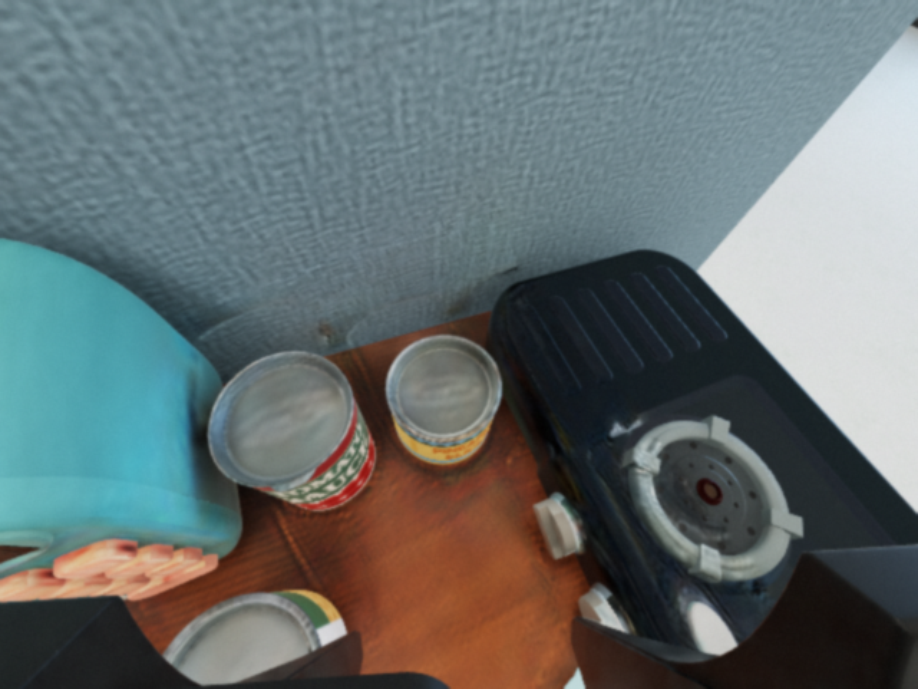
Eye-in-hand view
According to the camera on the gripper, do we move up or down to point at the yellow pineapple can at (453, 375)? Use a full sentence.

To face the yellow pineapple can at (453, 375) head-on, the arm should shift in its camera frame up.

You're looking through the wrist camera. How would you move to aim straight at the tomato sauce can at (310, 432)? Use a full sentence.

Relative to where the gripper currently aims, the tomato sauce can at (310, 432) lies 2.8 in to the left and 1.9 in up.

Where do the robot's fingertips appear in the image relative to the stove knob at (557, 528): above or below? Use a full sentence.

The robot's fingertips appear below the stove knob at (557, 528) in the image.

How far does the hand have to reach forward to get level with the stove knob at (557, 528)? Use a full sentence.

Looking down the gripper's axis, the fingertips are behind the stove knob at (557, 528) by 2.7 in.

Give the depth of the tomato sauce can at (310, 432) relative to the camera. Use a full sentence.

The tomato sauce can at (310, 432) has a depth from the camera of 7.0 in.

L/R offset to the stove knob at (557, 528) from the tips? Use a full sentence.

The side offset from the fingertips to the stove knob at (557, 528) works out to 2.1 in to the right.

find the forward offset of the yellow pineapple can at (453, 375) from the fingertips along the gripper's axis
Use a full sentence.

For the fingertips to be even with the yellow pineapple can at (453, 375), the arm must advance 4.4 in.

